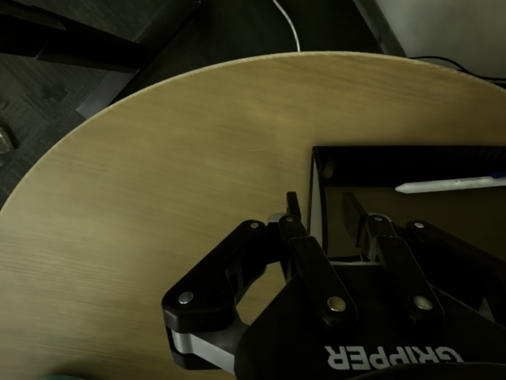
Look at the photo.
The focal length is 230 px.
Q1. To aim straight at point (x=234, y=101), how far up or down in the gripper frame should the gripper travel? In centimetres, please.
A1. 6.9 up

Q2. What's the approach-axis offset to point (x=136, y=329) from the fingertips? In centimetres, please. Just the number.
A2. 7.0

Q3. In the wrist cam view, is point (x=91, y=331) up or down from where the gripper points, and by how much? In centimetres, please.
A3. 22.4 down

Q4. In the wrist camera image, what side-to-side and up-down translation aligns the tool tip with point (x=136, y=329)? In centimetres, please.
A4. 21.6 left, 22.1 down

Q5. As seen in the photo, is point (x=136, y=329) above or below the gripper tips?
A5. below

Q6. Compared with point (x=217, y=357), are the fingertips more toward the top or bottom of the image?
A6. top

